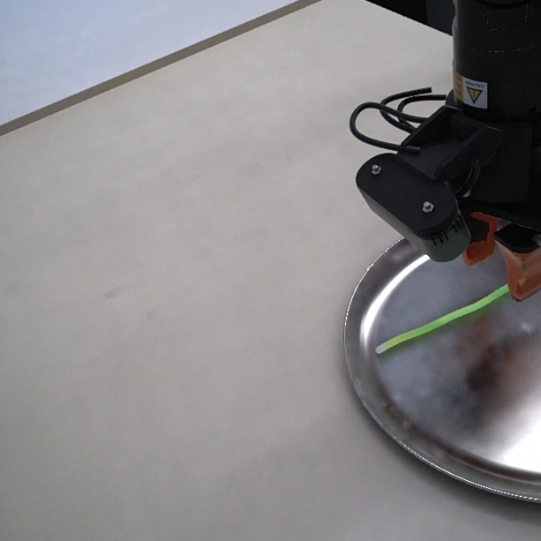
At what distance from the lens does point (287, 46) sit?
892mm

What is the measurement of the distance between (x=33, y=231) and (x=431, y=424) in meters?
0.49

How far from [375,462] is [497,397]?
92mm

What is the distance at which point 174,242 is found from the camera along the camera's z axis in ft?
2.00

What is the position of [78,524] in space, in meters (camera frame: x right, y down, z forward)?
(-0.128, 0.170, 0.409)

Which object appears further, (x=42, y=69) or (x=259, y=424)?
(x=42, y=69)

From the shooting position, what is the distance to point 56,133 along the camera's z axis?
0.86 m

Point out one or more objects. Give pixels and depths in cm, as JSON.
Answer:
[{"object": "long thin green stalk", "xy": [412, 334], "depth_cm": 45.0}]

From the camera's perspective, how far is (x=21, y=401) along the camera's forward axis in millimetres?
502

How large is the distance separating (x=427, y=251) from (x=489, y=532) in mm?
163

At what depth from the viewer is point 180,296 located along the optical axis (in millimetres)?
550

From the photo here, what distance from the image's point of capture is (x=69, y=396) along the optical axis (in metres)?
0.49

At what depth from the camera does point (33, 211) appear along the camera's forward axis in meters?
0.72

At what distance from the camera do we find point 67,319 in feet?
1.85

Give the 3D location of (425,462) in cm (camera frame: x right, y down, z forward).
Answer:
(9.3, 11.5, 36.8)

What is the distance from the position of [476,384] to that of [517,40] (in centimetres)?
22.2

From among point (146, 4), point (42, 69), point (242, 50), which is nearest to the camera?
point (242, 50)

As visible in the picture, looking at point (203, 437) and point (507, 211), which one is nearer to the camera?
point (507, 211)
